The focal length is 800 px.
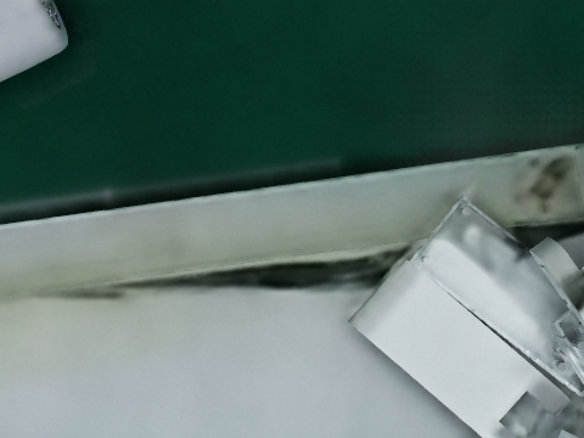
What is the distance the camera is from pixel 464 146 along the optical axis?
1.344 ft

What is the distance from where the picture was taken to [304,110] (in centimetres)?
41.0

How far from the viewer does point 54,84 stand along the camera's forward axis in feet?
1.350

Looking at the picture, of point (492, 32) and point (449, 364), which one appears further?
point (492, 32)

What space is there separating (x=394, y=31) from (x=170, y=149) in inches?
5.13

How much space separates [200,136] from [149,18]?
0.219 ft

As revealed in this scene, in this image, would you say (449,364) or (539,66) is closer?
(449,364)

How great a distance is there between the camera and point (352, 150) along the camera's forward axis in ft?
1.344

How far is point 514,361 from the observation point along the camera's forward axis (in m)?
0.377

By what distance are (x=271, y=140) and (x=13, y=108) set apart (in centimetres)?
13.4

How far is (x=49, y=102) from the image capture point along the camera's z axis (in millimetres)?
411

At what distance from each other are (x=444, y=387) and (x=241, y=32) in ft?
0.671

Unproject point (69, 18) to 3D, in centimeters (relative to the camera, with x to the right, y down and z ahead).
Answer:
(-11.5, -10.3, 41.2)

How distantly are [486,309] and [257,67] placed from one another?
0.549ft

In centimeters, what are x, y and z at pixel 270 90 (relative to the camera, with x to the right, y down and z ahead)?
(-1.1, -6.6, 41.1)

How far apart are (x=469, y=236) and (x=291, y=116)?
108 millimetres

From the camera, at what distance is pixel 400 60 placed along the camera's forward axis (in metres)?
0.411

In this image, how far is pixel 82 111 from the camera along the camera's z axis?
0.411m

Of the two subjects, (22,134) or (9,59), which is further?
(22,134)

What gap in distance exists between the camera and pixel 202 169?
0.410 metres

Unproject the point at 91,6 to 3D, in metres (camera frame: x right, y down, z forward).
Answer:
(-0.103, -0.110, 0.413)
